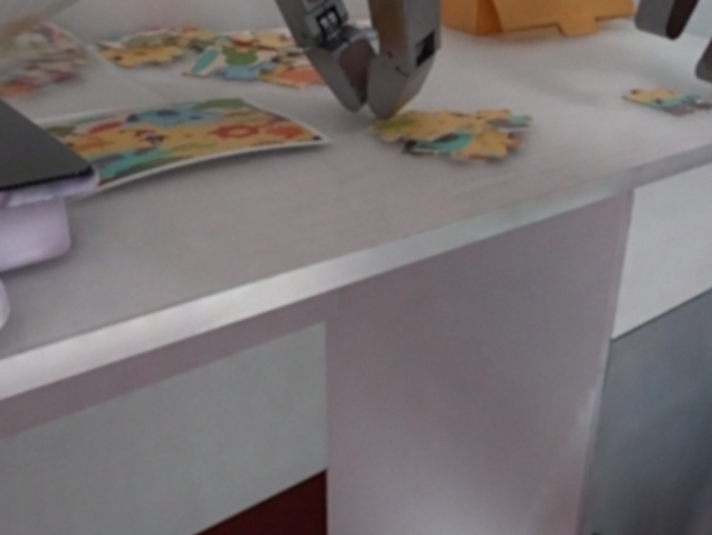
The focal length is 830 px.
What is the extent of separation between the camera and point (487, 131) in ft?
1.779

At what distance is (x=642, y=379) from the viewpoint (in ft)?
2.316

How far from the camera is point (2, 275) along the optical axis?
0.375 m

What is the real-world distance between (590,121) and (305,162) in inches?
8.77

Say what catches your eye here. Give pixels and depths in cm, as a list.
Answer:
- orange puzzle box (546,2): 83.9 cm
- picture card (183,125): 53.8 cm

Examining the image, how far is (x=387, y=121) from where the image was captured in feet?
1.840

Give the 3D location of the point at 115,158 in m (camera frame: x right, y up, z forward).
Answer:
(-0.130, 0.063, 0.488)

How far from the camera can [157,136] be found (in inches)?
20.51

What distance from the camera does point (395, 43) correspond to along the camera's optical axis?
1.644 ft

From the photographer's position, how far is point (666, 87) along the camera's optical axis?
67.8 cm

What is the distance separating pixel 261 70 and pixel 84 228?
29.1 cm

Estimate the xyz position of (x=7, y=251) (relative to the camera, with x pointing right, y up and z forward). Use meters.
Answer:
(-0.141, 0.008, 0.371)

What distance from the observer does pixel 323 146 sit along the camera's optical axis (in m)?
0.526

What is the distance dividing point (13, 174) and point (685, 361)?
603 millimetres
